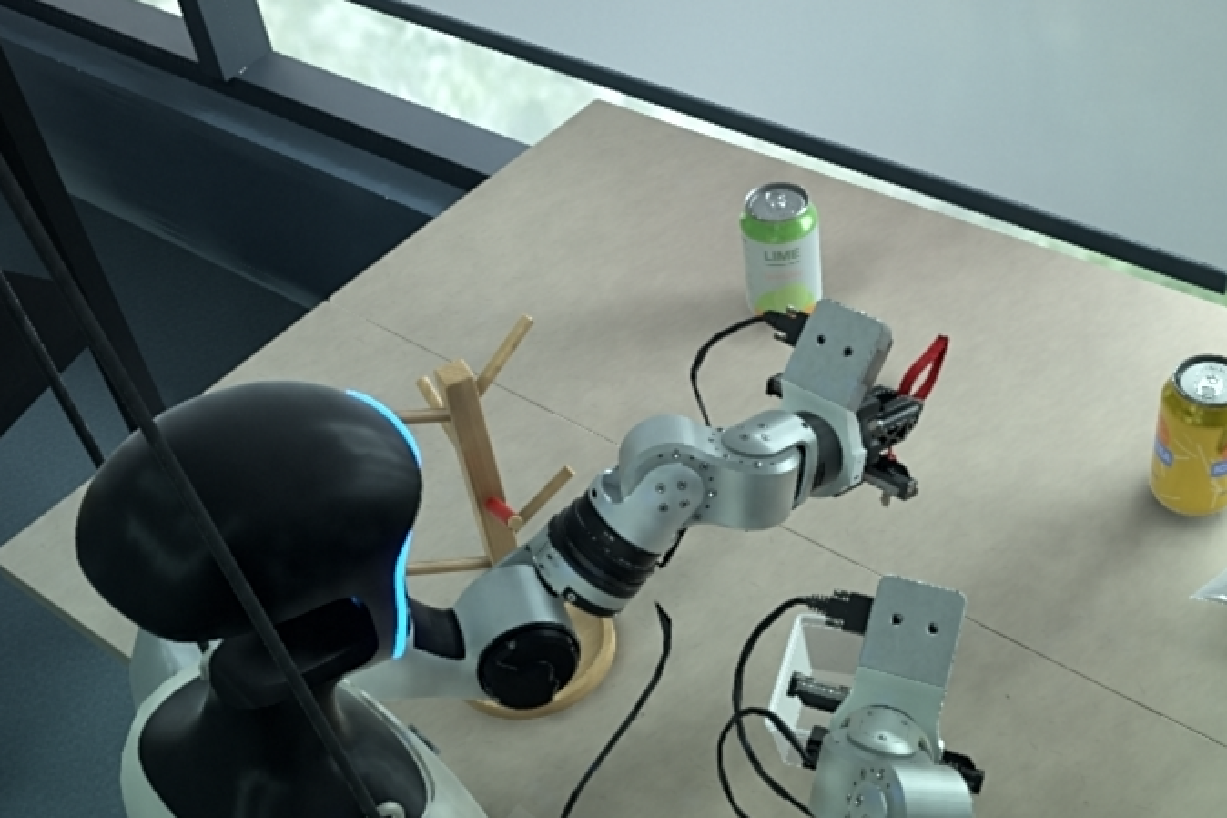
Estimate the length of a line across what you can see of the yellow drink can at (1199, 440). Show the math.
Real size ≈ 12.1 cm
Edges: (1185, 515), (1217, 355)
Size in pixels = √((1217 - 1185)² + (515 - 355)²) = 163 px
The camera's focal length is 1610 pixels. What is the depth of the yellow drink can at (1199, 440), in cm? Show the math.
Depth = focal length × real size / size in pixels = 1610 × 12.1 / 163 = 119.5 cm
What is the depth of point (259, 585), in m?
0.64
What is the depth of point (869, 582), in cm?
119.9
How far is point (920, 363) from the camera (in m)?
1.04
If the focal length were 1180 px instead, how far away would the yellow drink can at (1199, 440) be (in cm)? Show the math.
Depth = focal length × real size / size in pixels = 1180 × 12.1 / 163 = 87.6 cm
